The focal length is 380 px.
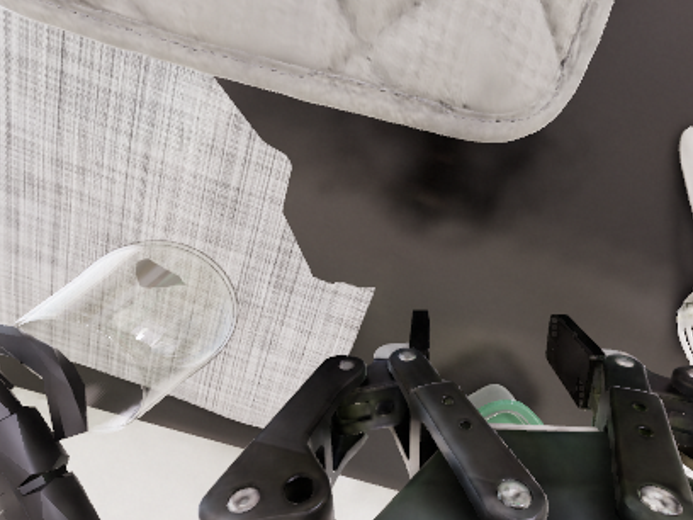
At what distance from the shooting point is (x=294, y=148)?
0.256m

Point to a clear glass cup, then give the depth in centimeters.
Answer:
(135, 303), 21.1 centimeters

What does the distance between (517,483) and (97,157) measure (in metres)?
0.309

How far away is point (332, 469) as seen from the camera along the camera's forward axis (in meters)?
0.102

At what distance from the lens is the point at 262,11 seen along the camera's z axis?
0.392 ft

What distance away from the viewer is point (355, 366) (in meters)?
0.113

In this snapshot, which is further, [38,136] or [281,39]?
[38,136]

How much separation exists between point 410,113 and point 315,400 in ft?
0.300

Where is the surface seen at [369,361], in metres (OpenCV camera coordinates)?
(0.023, 0.082, 0.302)

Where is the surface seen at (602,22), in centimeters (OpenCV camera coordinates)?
(8.0, -7.3, 10.4)

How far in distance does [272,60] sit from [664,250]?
272 mm

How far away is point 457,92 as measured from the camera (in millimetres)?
117

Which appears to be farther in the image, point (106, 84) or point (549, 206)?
point (106, 84)

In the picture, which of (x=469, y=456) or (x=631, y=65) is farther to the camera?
(x=631, y=65)

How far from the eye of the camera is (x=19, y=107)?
0.282 m

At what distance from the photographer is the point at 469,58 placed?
11.3cm

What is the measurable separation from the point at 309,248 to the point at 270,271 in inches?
1.38

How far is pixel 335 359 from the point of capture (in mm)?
118
